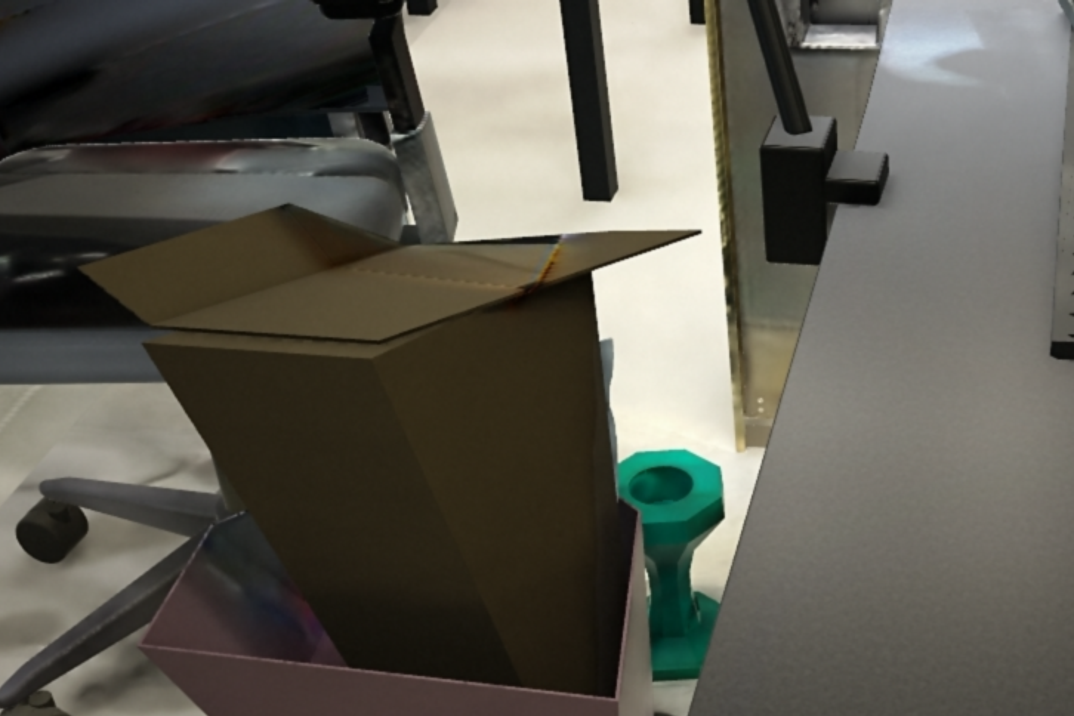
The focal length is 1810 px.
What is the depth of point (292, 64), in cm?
181.6
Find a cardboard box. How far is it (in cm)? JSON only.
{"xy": [428, 426], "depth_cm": 153.1}
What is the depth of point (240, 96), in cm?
185.0
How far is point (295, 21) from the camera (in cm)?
179.0
